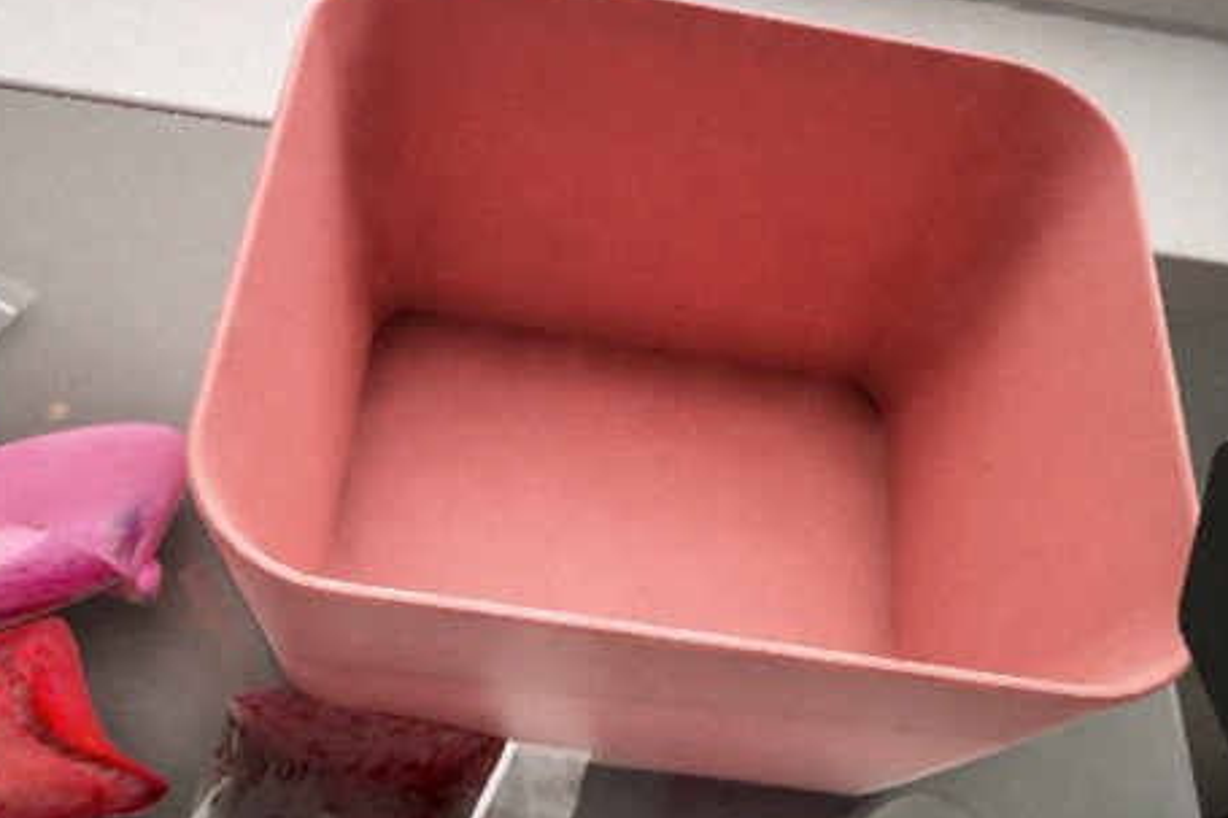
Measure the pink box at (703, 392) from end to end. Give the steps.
Actual size ≈ 17.4 cm
Endpoints: (221, 304), (1195, 483)
Size in the image = √((1195 - 221)² + (483 - 304)²) = 990 px
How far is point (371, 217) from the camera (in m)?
0.30
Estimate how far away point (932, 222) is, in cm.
29.5
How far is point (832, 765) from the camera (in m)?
0.26
